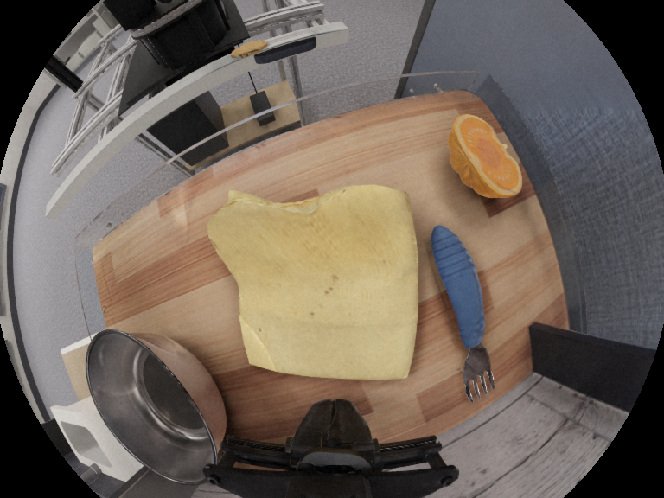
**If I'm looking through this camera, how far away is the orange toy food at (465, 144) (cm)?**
roughly 11.2cm

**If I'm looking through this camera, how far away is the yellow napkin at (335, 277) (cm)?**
roughly 12.9cm

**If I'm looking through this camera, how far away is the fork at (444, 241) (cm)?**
roughly 12.7cm

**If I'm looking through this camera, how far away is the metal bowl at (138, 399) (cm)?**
roughly 12.2cm

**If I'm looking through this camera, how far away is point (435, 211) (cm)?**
roughly 14.2cm

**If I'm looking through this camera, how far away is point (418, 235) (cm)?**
roughly 14.1cm

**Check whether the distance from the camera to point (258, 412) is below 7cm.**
no

